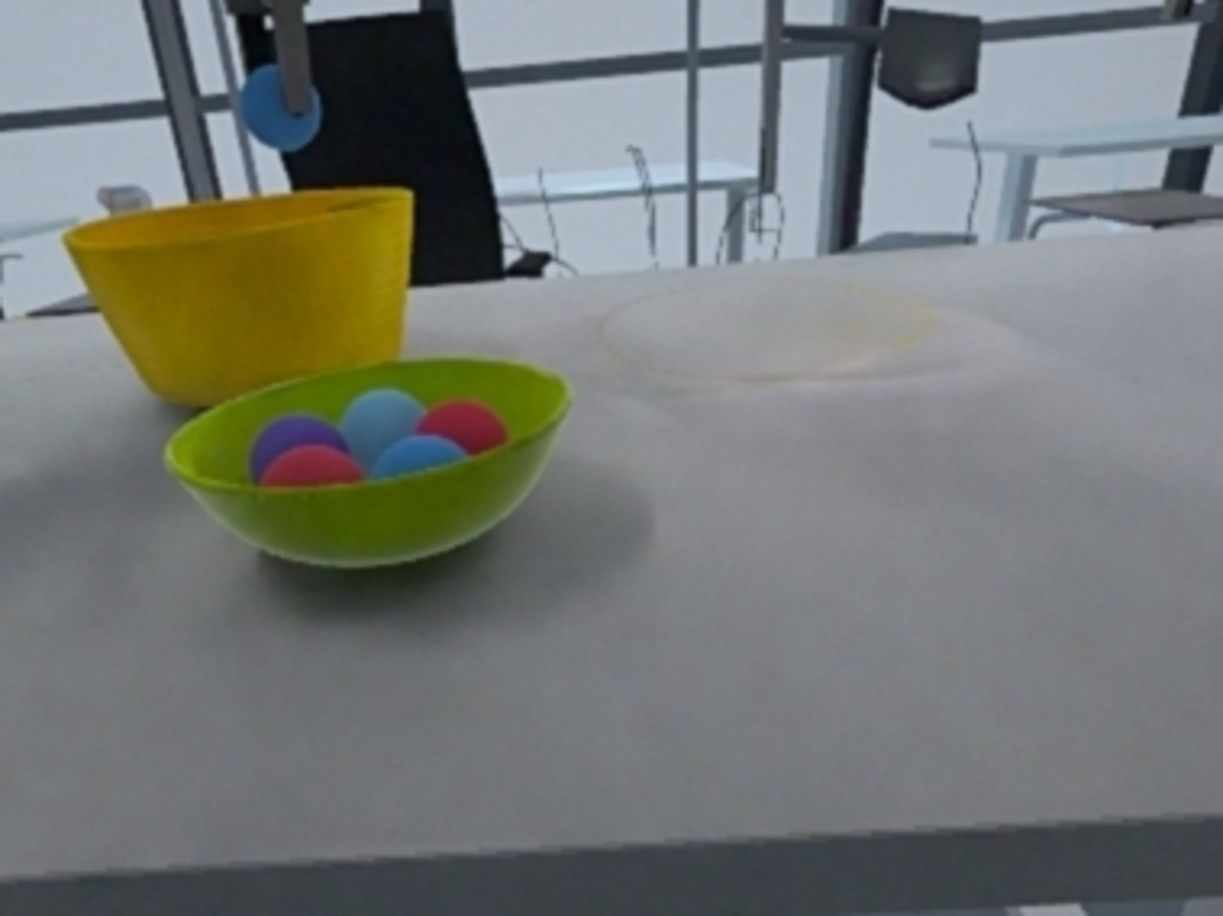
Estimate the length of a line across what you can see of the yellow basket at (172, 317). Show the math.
Physical span ≈ 17.5 cm
Opposite edges: (103, 317), (409, 279)
Span in the image = √((409 - 103)² + (317 - 279)²) = 308 px
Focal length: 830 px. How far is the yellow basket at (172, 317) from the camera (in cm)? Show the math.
Depth = focal length × physical span / span in the image = 830 × 17.5 / 308 = 47.2 cm
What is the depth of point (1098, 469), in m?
0.33
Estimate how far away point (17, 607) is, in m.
0.30
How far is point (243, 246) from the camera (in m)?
0.43
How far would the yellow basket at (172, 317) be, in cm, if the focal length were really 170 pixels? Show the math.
Depth = focal length × physical span / span in the image = 170 × 17.5 / 308 = 9.7 cm
